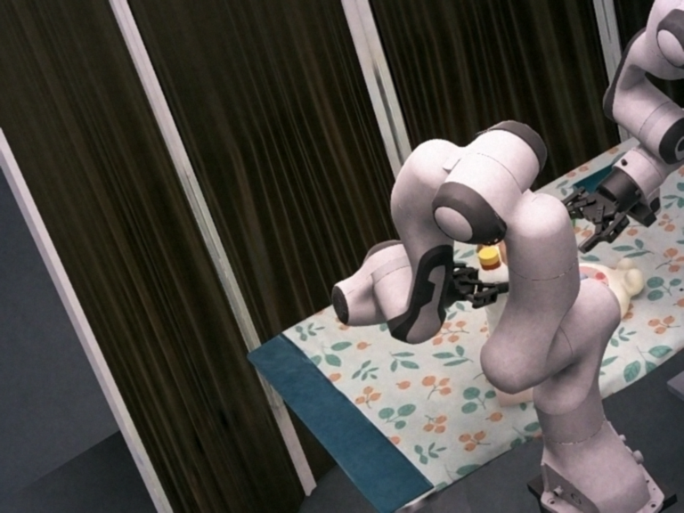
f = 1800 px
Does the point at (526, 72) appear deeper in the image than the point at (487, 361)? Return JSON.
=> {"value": true}
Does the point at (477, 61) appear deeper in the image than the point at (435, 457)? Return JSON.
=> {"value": true}
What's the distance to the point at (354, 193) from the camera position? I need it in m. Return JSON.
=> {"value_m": 4.14}
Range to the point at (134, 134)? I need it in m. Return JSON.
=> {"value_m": 3.61}
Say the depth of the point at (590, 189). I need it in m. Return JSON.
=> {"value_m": 3.77}
